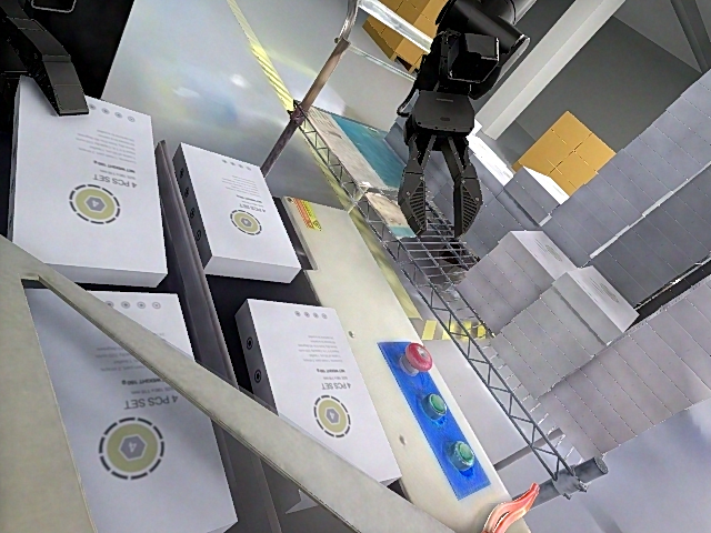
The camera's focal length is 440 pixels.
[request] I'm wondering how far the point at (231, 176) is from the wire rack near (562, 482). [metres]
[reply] roughly 0.635 metres
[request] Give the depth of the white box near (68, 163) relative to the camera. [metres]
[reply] roughly 0.387 metres
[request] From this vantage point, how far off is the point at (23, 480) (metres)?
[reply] roughly 0.216 metres
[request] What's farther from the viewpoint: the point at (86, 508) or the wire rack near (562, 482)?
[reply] the wire rack near (562, 482)
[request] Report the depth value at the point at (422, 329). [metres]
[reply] roughly 2.096 metres
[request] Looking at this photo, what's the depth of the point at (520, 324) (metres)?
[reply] roughly 0.712 metres
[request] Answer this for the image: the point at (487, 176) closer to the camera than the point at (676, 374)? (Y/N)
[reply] N
